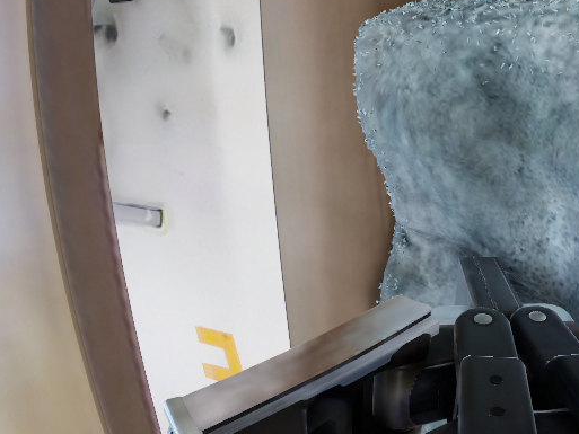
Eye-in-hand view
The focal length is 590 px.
distance from camera to the light blue towel at 560,85 (inches): 5
far object the spot at 112,38 vs the spot at 377,333: spot at 112,38
3D dist the light blue towel at 560,85 to the spot at 237,165 (inches): 44
measured distance the spot at 377,333 to the spot at 259,31 (inches): 42
the spot at 259,31 camera depth (inches): 43
the spot at 103,237 camera depth (inches): 5
